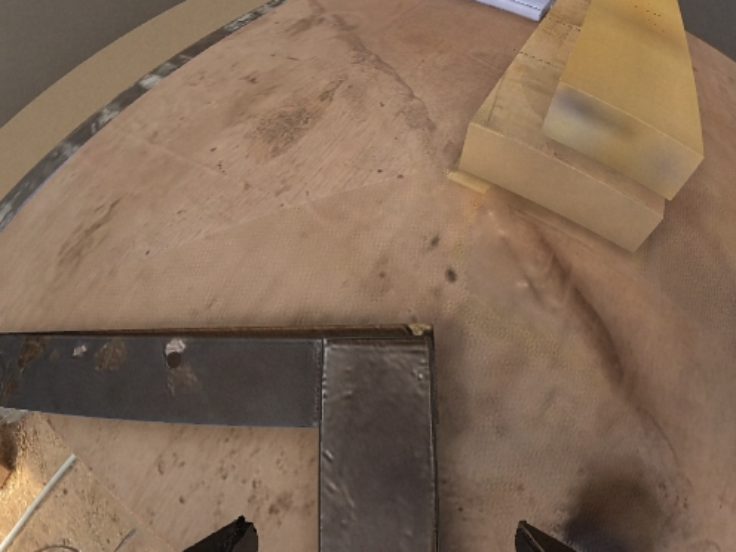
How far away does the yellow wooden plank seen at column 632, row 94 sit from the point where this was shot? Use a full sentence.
Measured from the camera, the yellow wooden plank seen at column 632, row 94 is 15.1 cm away.

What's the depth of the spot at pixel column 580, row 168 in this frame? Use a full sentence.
As far as I can tell, the spot at pixel column 580, row 168 is 16.6 cm from the camera.

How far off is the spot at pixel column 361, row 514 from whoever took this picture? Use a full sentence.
As far as I can tell, the spot at pixel column 361, row 514 is 11.4 cm from the camera.

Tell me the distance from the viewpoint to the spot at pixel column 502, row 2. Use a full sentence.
Seen from the camera, the spot at pixel column 502, row 2 lies at a depth of 30.1 cm.

